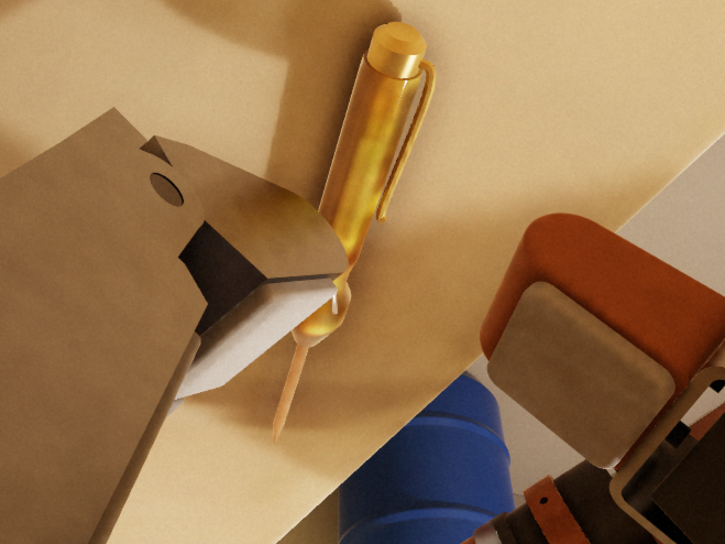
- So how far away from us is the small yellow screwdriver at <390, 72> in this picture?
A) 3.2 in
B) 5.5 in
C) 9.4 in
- B
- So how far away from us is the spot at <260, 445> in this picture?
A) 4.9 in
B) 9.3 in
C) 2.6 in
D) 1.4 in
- B
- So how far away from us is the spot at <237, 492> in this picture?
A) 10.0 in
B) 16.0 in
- A
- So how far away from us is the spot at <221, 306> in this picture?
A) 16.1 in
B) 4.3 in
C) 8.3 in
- B
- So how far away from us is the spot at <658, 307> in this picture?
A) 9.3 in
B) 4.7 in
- B
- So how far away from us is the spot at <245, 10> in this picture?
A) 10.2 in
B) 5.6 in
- B
